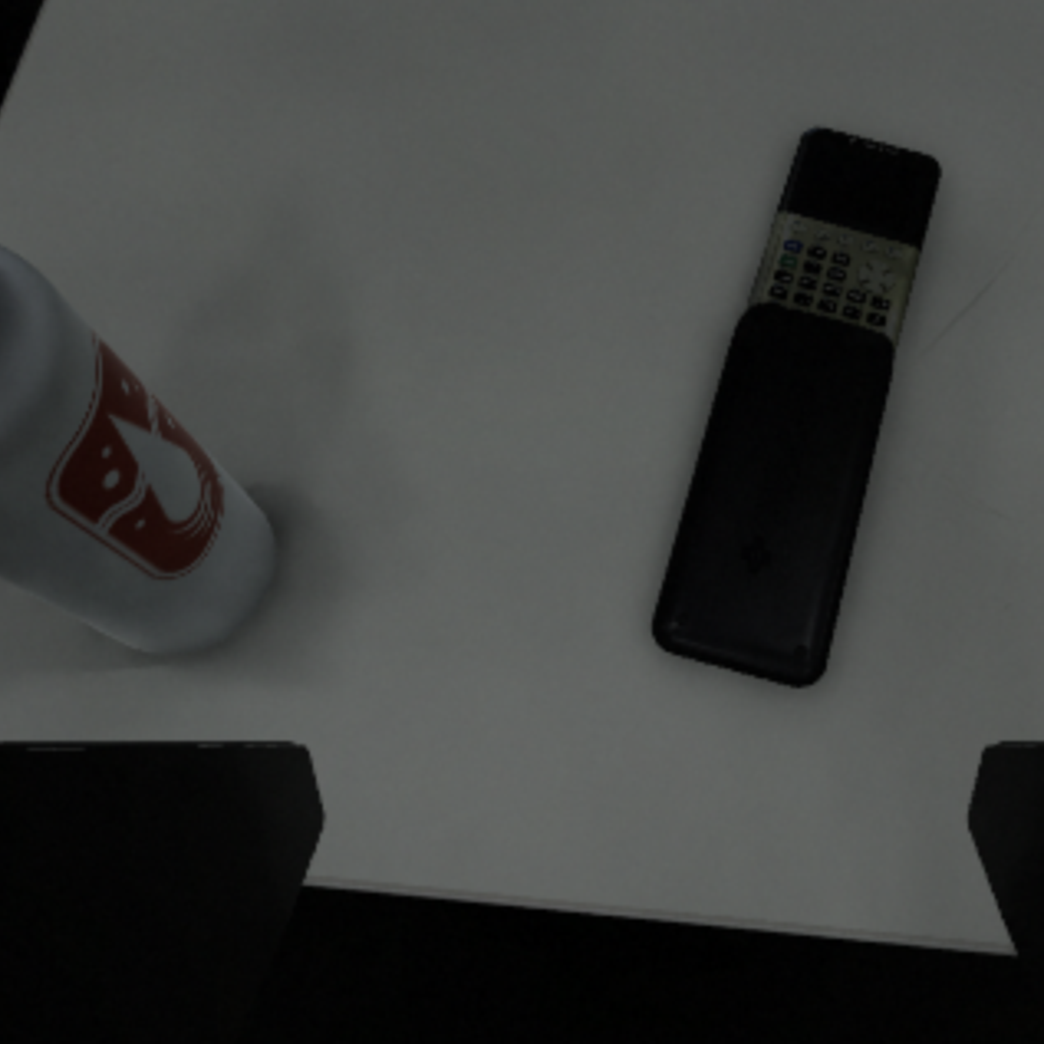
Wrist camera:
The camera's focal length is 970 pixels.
Input: Compare the depth of the black calculator cover at (722, 577) and the white water bottle at (34, 393); which is closer to the camera?
Options: the black calculator cover | the white water bottle
Output: the white water bottle
Input: is the black calculator cover at (722, 577) over 4 centimeters wide
Options: No | Yes
Output: Yes
